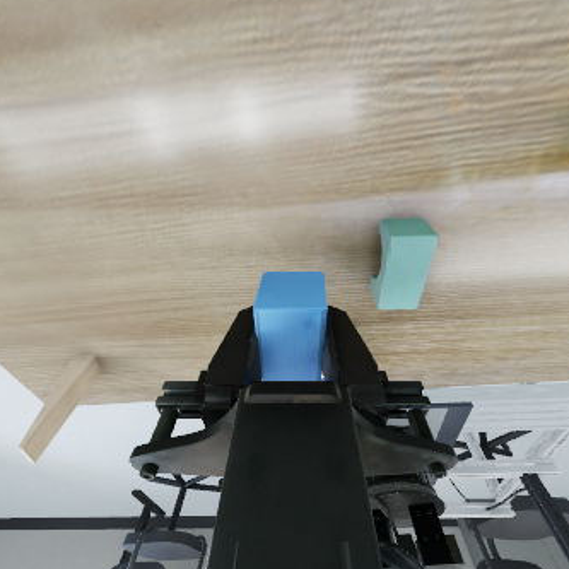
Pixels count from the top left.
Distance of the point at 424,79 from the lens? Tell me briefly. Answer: Estimated at 5.4 inches.
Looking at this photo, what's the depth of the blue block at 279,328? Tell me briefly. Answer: 4.3 inches from the camera.
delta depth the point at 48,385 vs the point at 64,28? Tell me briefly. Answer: Estimated 7.6 inches.
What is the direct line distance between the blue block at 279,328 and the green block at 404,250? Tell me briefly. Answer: About 4.2 inches apart.
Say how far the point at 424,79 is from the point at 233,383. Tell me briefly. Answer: About 7.2 inches, straight-line.
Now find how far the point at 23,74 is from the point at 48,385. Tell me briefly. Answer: Around 12.8 inches, point to point.
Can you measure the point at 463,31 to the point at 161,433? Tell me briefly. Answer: Roughly 8.9 inches.
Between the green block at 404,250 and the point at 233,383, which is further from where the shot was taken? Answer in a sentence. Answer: The green block at 404,250 is the farther one.
